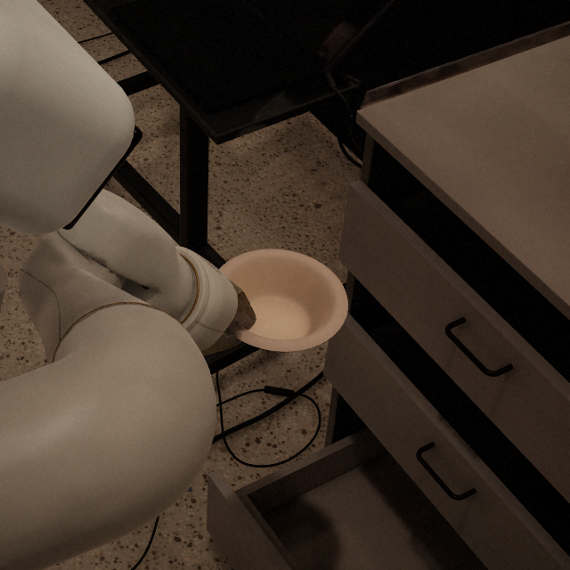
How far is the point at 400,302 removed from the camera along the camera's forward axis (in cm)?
148.9

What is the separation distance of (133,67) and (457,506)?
168.5 cm

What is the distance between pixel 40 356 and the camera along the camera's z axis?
2.175m

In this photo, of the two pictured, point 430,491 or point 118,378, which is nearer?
point 118,378

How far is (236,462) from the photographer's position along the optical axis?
2.025m

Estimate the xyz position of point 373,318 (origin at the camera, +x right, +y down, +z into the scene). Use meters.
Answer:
(0.131, 0.049, 1.704)

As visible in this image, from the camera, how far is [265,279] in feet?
4.096

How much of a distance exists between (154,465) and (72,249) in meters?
0.369

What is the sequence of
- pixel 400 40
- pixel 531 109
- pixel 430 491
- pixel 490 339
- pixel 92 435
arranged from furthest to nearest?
pixel 400 40 → pixel 430 491 → pixel 531 109 → pixel 490 339 → pixel 92 435

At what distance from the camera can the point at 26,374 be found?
60.7cm

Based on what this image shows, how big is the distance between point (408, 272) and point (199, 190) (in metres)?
0.773

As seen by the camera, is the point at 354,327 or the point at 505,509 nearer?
the point at 505,509

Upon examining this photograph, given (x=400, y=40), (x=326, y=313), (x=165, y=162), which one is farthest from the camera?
(x=165, y=162)

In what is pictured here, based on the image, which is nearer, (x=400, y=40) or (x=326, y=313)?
(x=326, y=313)

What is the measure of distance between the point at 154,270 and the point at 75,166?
360 mm

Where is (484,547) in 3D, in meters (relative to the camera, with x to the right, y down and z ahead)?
(0.262, 0.346, 1.522)

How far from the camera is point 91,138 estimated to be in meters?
0.604

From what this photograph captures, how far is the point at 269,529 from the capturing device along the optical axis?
5.523 ft

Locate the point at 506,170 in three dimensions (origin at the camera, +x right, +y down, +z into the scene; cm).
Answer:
(25.8, -13.3, 134.6)

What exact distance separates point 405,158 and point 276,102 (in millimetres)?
406

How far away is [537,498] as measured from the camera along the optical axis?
155.2 centimetres

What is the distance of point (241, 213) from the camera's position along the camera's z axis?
98.53 inches

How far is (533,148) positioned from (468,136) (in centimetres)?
7.9
